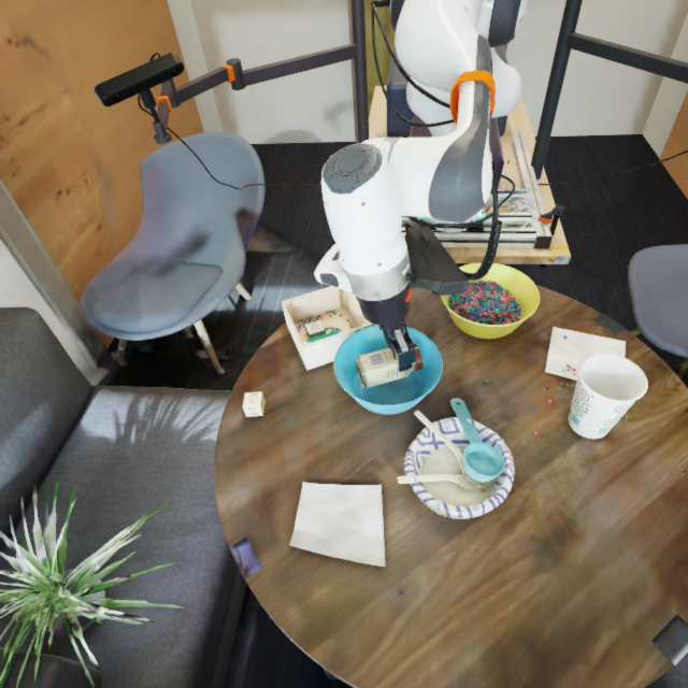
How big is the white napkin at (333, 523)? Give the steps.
Real span: about 12.2 cm
Edge pixels: (295, 522), (383, 525)
Apparent span = sqrt((383 - 295)^2 + (525 - 522)^2) = 88 px
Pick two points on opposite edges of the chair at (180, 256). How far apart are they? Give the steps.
Real span: about 94.9 cm
Edge pixels: (148, 339), (230, 133)
Apparent span = sqrt((230 - 148)^2 + (339 - 133)^2) = 222 px
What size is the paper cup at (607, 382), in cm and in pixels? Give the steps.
Real span: about 12.9 cm
Edge pixels: (569, 423), (629, 360)
Apparent span = sqrt((629 - 569)^2 + (423 - 360)^2) = 87 px
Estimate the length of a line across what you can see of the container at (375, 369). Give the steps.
Real span: about 5.4 cm
Edge pixels: (380, 349), (389, 381)
Apparent span = sqrt((389 - 380)^2 + (381 - 349)^2) = 33 px
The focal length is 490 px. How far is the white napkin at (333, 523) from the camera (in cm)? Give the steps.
Depth = focal length * real span / apparent span = 490 * 12.2 / 88 = 67.9 cm
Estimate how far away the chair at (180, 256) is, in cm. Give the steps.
Depth = focal length * real span / apparent span = 490 * 94.9 / 222 = 209.5 cm
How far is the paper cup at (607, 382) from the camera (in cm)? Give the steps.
Depth = focal length * real span / apparent span = 490 * 12.9 / 87 = 72.7 cm
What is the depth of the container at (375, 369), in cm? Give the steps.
Depth = focal length * real span / apparent span = 490 * 5.4 / 33 = 80.2 cm
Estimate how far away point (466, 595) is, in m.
0.61
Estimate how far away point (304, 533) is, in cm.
67.2
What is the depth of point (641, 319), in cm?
175.1
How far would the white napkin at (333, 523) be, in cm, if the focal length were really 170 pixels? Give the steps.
Depth = focal length * real span / apparent span = 170 * 12.2 / 88 = 23.6 cm
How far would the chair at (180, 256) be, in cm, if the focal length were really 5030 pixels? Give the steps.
Depth = focal length * real span / apparent span = 5030 * 94.9 / 222 = 2150.2 cm
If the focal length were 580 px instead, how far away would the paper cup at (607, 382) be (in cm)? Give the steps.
Depth = focal length * real span / apparent span = 580 * 12.9 / 87 = 86.0 cm
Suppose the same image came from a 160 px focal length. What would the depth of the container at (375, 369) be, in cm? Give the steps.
Depth = focal length * real span / apparent span = 160 * 5.4 / 33 = 26.2 cm
